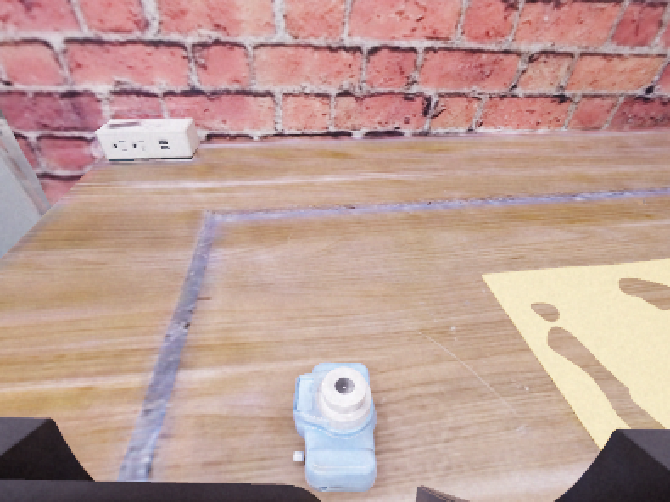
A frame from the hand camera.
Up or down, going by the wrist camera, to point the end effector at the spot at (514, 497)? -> down
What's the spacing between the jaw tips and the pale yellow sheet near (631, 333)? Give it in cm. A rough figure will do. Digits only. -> 32
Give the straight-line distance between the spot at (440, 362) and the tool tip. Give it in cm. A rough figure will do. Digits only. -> 16
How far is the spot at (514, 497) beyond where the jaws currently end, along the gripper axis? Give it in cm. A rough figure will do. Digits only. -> 5
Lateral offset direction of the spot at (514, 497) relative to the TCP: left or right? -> right
